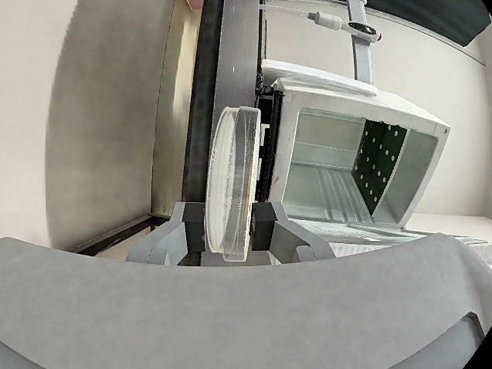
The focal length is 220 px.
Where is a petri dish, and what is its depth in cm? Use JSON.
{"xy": [247, 164], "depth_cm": 8.9}
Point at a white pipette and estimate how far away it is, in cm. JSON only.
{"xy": [322, 21], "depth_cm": 34.7}
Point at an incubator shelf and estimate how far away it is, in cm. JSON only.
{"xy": [385, 170], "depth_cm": 44.2}
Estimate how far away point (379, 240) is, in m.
0.22
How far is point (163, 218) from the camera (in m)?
0.35
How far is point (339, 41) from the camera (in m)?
0.89
